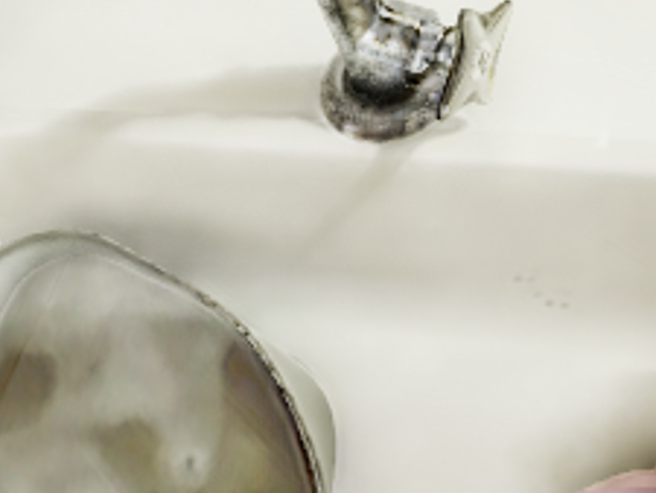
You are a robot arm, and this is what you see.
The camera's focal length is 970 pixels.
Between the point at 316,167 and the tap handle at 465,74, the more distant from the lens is the point at 316,167.
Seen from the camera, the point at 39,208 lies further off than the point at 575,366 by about 2.4 inches.
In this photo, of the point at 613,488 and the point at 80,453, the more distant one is the point at 80,453.
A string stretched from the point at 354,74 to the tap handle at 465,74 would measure 2.2 inches.
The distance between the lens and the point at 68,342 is 16.6 inches.
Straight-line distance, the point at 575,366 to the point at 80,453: 8.1 inches.
